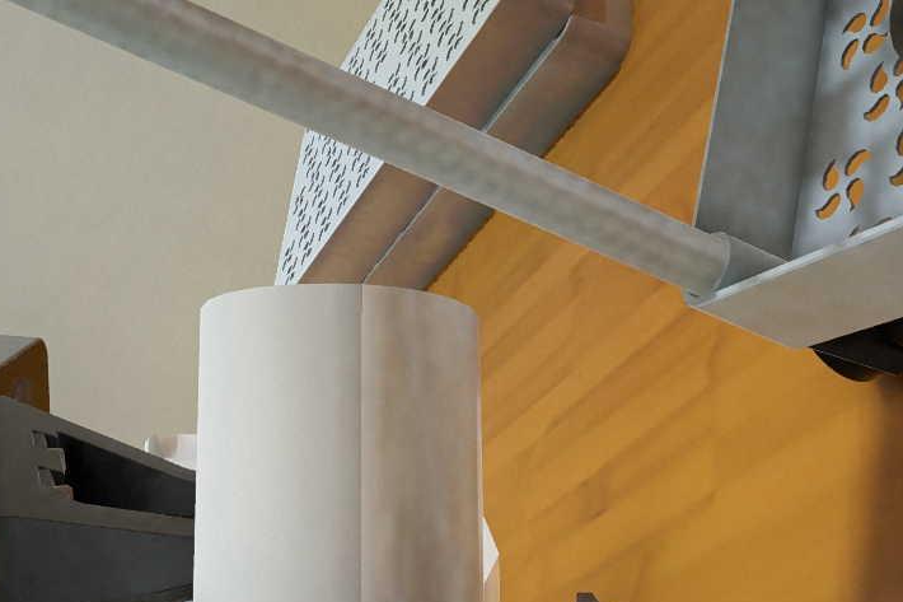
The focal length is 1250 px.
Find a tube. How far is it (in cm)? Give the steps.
Location: (393, 133)
Edges: (358, 149), (384, 89)
Size in pixels = sqrt((384 - 358)^2 + (149 - 89)^2) = 65 px
Physical size ≈ 1.5 cm
Depth = focal length * physical size / size in pixels = 1250 * 1.5 / 65 = 28.8 cm
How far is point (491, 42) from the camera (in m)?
0.62
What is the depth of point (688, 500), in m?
0.44
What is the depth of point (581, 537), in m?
0.50
